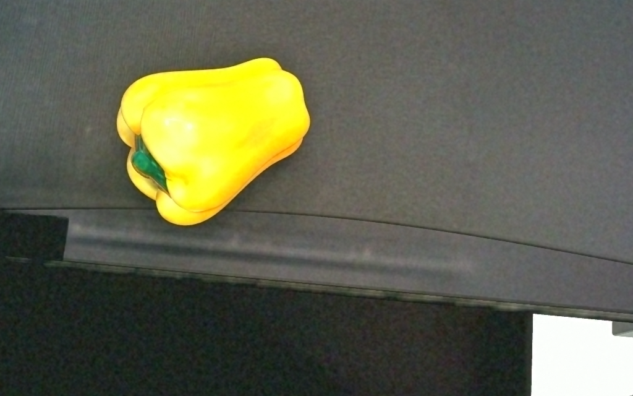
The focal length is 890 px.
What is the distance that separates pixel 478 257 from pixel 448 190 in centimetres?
2.6

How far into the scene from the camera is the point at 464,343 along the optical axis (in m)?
1.062

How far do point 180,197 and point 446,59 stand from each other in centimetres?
11.9

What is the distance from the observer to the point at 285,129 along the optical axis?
0.285 meters

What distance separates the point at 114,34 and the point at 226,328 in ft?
2.495

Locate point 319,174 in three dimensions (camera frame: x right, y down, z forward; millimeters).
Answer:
(1, -8, 313)

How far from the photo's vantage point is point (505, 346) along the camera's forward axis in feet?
3.492

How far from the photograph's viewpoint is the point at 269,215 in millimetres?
310

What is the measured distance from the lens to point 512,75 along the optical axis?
1.072 feet

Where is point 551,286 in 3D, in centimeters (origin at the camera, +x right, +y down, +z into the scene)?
(8.2, 3.1, 31.0)

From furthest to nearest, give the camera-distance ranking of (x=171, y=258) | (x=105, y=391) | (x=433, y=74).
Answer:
(x=105, y=391)
(x=433, y=74)
(x=171, y=258)

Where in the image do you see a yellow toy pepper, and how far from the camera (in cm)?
(209, 127), 26.2 cm

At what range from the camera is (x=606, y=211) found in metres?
0.316

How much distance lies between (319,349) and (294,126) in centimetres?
79.0

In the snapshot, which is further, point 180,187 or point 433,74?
point 433,74

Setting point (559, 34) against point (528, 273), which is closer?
point (528, 273)

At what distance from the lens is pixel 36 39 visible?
0.319 metres

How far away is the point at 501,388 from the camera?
1.052 metres
